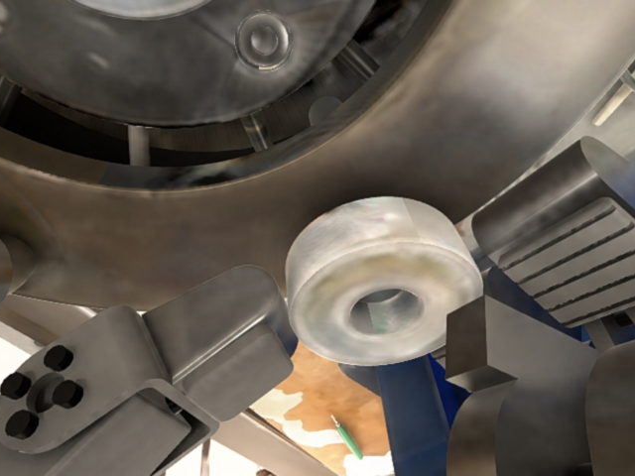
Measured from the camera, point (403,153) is 0.087 meters away.
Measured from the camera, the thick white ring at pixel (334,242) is 0.072 meters away.
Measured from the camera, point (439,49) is 0.074 meters away.
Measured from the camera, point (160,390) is 0.067 meters away.
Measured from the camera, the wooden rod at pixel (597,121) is 0.172 meters away.
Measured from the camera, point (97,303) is 0.105 meters away.
